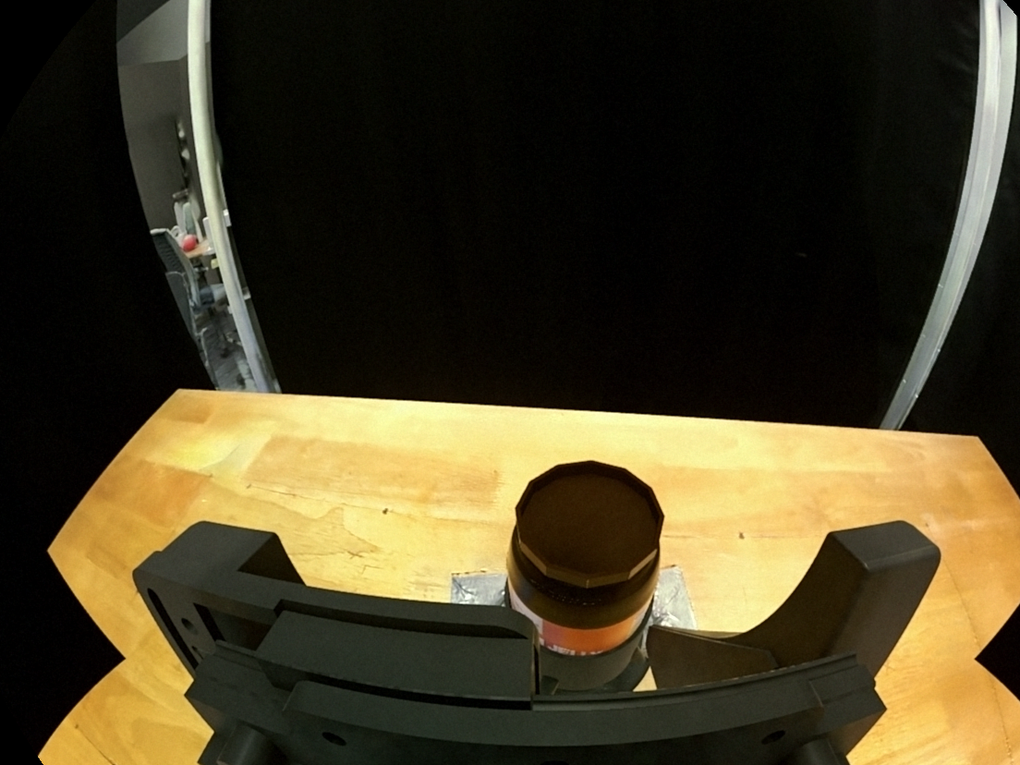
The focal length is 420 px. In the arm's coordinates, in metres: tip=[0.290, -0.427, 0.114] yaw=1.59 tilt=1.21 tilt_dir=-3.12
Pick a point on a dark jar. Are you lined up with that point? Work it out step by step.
Dark jar: at (588, 562)
Where the gripper would land if lowered vertically: (550, 693)
Offset right in the image: about 0.014 m
Offset up in the image: about 0.025 m
Image right, in the arm's axes = (cos(yaw), sin(yaw)) = (cos(1.59), sin(1.59)) = (-0.019, 1.000)
Image up, in the arm's axes = (-sin(yaw), cos(yaw)) = (-1.000, -0.019)
Move = offset right * image right + offset up * image up = 0.014 * (-0.019, 1.000) + 0.025 * (-1.000, -0.019) = (-0.025, 0.014) m
New position = tip + move = (0.290, -0.427) + (-0.025, 0.014) = (0.265, -0.413) m
Length of the move = sqrt((-0.025)^2 + 0.014^2) = 0.029 m
Lined up (within 0.02 m)? 0.029 >= 0.02, so no
